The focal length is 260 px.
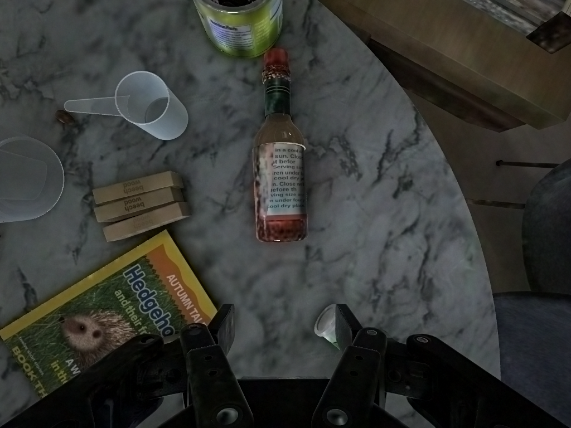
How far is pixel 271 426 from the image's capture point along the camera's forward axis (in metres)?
0.065

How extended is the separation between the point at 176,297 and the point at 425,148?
0.302 m

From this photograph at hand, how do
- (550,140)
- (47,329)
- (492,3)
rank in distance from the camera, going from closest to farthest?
(47,329), (492,3), (550,140)

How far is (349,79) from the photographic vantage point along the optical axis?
0.273 m

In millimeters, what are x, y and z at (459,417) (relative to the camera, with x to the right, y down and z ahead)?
(55, 64, 81)

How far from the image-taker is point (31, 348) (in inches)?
10.04

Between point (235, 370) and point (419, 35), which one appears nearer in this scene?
point (235, 370)

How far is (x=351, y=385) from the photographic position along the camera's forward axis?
0.230 ft

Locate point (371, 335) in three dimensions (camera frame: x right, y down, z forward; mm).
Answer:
(36, 51, 108)

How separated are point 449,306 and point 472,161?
100.4 cm

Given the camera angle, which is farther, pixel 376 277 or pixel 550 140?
pixel 550 140

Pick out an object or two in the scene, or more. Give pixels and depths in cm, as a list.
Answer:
- round container (235,24): 22.2 cm
- white measuring scoop (136,94): 24.2 cm
- red sauce bottle (275,173): 22.1 cm
- wooden block (175,181): 24.8 cm

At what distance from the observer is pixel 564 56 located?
307mm

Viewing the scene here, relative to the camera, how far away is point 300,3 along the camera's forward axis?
271mm

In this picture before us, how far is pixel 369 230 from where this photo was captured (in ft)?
0.894

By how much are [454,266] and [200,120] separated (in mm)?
311

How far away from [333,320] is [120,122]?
0.958 feet

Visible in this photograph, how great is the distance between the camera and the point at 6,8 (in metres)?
0.264
